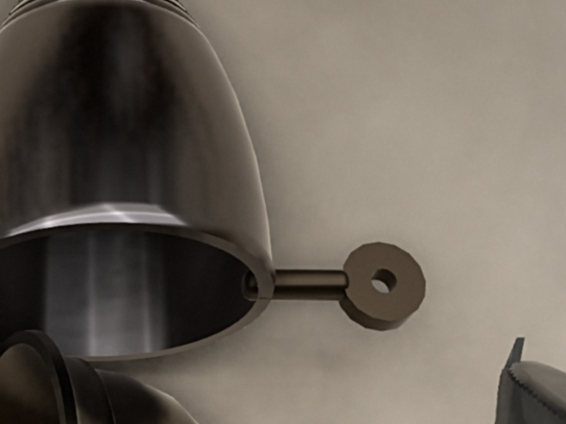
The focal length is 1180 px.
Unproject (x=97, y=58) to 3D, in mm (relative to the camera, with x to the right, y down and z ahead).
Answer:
(-26, -21, 162)

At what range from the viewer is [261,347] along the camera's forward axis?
0.668 feet

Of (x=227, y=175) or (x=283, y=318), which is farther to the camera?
(x=283, y=318)

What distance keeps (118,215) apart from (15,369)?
0.045 m

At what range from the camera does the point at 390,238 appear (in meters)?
0.211

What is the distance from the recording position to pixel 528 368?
0.107 metres

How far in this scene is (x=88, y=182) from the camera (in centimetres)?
15.0

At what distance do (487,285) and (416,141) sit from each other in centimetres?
2.9

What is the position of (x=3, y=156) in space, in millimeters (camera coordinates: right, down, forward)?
(-37, -7, 155)

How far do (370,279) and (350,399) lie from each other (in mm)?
37

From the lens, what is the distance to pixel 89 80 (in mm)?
159

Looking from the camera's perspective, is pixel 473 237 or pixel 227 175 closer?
pixel 227 175

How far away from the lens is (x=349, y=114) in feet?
0.697

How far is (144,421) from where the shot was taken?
16.2 centimetres

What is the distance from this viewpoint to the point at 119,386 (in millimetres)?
167

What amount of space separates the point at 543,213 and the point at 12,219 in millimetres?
105
